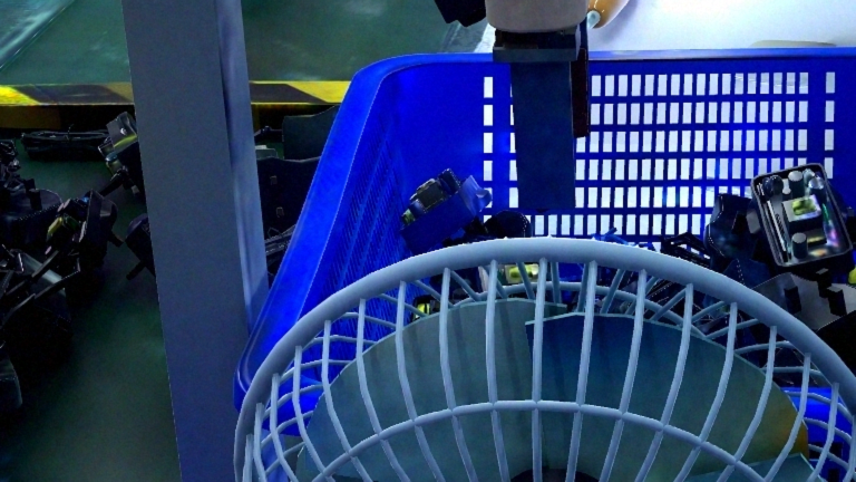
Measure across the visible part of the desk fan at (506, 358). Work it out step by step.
True span ≈ 20.1 cm
Endpoints: (266, 358), (839, 358)
Span in pixels = 839 - 266 = 573 px
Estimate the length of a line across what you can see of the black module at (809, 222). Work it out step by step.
True span ≈ 5.7 cm
Endpoints: (751, 236), (847, 214)
Span in pixels = sqrt((847 - 751)^2 + (236 - 214)^2) = 98 px
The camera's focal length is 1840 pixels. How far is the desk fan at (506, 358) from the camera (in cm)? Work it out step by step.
Depth = focal length * true span / span in pixels = 1840 * 20.1 / 573 = 64.5 cm
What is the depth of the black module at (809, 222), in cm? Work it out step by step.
Depth = focal length * true span / span in pixels = 1840 * 5.7 / 98 = 107.0 cm
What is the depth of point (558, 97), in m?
0.848
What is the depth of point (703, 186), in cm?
118.1
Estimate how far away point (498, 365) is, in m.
0.651
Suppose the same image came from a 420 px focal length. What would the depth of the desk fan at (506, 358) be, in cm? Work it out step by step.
Depth = focal length * true span / span in pixels = 420 * 20.1 / 573 = 14.7 cm
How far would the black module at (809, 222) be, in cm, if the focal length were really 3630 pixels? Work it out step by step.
Depth = focal length * true span / span in pixels = 3630 * 5.7 / 98 = 211.1 cm
